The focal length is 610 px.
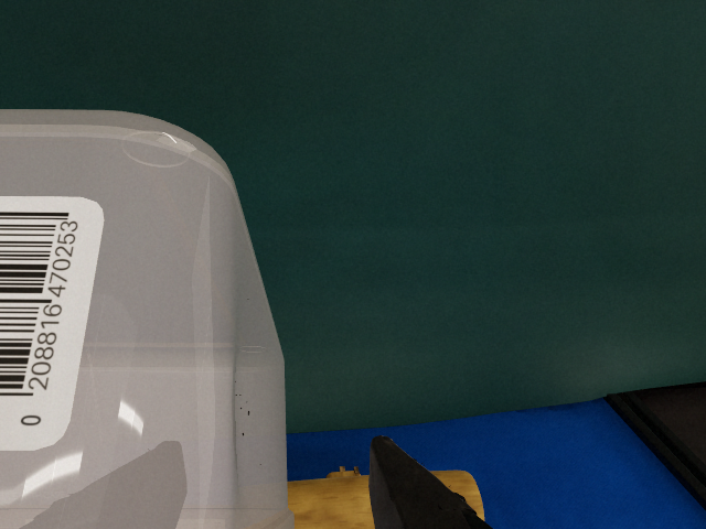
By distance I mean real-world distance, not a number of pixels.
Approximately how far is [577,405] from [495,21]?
26.2 centimetres

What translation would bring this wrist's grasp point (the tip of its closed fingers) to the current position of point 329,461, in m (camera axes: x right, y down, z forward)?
(0.001, 0.086, 0.256)

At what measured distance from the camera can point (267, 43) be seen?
360 mm

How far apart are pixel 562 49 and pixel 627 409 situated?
9.22 inches

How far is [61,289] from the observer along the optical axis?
68 mm

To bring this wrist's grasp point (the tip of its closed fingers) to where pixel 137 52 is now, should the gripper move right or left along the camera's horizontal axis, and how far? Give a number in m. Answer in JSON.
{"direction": "left", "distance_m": 0.110}

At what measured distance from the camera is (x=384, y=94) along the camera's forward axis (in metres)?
0.377

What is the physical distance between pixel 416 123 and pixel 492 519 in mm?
236

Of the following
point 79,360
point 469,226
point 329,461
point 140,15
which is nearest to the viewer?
point 79,360

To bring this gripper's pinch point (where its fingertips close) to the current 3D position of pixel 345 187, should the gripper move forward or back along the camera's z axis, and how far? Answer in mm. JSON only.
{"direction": "forward", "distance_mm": 271}

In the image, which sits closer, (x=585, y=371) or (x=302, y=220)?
(x=302, y=220)

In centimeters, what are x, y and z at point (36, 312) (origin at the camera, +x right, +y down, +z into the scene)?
(-3.5, 0.5, 6.7)

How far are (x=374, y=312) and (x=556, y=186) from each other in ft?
0.480

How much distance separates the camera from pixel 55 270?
0.069 metres

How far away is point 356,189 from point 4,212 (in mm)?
329

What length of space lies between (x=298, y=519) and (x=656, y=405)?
296 mm

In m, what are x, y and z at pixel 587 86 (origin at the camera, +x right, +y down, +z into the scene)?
(0.147, -0.112, 0.390)

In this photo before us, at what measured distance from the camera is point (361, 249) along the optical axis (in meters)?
0.406

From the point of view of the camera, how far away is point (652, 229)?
42.7 cm

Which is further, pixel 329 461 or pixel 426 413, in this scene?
pixel 426 413

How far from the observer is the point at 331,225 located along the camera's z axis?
1.314ft

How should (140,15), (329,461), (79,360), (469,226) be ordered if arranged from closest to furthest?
(79,360), (140,15), (329,461), (469,226)

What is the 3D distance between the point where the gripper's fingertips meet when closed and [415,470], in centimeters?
3.1

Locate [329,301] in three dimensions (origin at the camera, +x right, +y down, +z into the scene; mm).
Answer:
(-16, 25, 410)

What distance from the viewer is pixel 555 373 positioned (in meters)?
0.427

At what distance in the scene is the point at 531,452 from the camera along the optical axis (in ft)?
1.289
